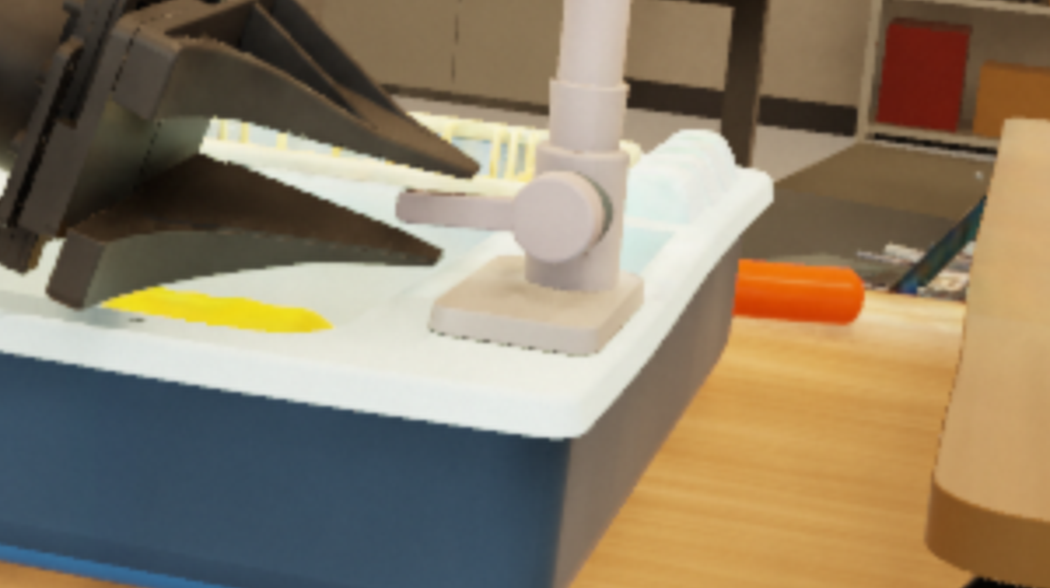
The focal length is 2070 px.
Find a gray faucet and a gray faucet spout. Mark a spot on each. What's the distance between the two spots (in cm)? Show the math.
Gray faucet: pixel (582, 316), depth ≈ 57.1 cm
Gray faucet spout: pixel (589, 124), depth ≈ 59.5 cm
Difference in the image plane ≈ 5.3 cm
Depth difference = 59.5 − 57.1 = 2.4 cm
Distance = √(difference in the image plane² + depth difference²) = √(5.3² + 2.4²) = 5.8 cm
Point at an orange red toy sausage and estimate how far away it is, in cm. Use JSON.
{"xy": [775, 295], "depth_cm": 95.6}
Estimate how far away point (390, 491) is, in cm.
54.5
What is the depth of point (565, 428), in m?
0.522
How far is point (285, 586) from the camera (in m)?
0.557
